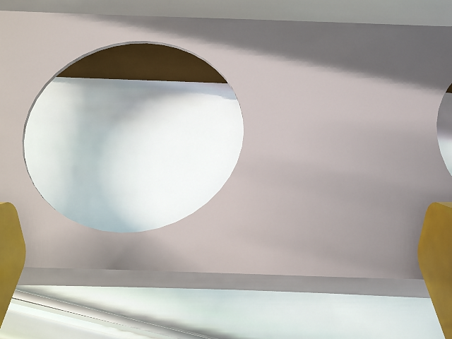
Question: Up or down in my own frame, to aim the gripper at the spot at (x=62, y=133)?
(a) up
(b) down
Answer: b

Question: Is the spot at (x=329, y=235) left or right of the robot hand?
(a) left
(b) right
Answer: b

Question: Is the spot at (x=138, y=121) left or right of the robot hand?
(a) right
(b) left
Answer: b

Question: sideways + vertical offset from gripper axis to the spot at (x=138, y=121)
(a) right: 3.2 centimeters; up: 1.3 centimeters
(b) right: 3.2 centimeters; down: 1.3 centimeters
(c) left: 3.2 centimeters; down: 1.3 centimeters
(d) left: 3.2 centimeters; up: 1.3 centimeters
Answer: c

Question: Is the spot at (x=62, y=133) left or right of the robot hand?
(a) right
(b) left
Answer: b

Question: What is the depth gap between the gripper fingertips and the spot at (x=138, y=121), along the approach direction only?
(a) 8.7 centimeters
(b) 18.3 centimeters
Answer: a

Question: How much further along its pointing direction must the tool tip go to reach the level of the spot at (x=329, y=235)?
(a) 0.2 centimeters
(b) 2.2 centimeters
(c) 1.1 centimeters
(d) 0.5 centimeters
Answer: b

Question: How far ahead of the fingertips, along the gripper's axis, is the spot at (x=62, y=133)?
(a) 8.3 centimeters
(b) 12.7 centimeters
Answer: a

